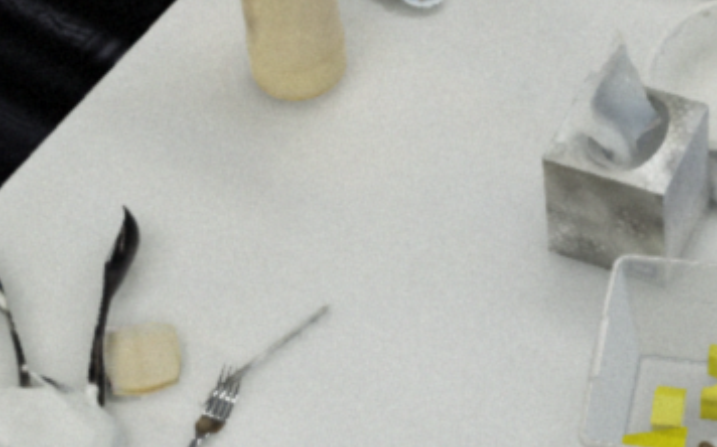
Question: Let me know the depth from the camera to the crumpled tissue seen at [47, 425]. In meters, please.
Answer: 2.40 m.

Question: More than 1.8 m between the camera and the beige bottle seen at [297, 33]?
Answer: Yes.

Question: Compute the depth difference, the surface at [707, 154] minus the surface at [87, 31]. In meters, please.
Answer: -1.28 m.

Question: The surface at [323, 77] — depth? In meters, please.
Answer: 2.64 m.

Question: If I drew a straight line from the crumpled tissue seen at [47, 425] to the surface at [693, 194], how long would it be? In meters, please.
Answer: 0.60 m.

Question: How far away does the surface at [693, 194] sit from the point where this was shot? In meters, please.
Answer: 2.48 m.

